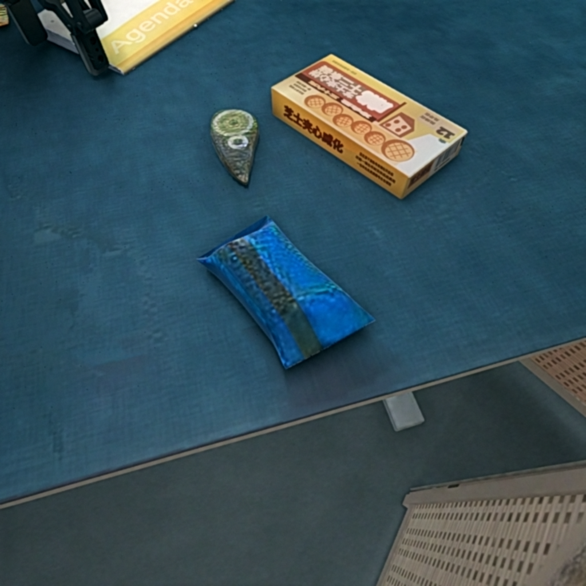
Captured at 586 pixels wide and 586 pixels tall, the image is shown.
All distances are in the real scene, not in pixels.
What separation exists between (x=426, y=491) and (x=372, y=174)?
2.240ft

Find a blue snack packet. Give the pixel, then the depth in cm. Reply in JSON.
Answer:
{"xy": [311, 324], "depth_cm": 21.9}

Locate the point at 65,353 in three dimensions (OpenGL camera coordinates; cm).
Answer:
(-14.0, -3.7, -24.3)

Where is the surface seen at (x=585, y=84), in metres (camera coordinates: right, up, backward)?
(0.279, 0.199, -0.375)

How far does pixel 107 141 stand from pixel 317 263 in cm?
21.8

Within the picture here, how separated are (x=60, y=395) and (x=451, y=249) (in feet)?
0.88

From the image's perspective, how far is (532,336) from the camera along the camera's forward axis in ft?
0.81

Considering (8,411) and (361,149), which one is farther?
(361,149)

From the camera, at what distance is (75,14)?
0.32 m

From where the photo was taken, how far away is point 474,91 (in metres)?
0.37

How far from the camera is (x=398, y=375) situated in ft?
0.77

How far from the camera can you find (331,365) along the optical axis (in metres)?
0.24

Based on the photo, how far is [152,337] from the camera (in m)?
0.25

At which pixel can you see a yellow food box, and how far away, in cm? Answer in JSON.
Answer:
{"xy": [360, 106], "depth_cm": 32.4}

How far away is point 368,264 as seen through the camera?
274 mm

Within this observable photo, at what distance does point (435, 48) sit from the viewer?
40.6 centimetres

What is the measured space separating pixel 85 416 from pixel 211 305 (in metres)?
0.10

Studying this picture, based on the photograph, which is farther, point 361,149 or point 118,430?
point 361,149

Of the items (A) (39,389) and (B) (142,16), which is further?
(B) (142,16)
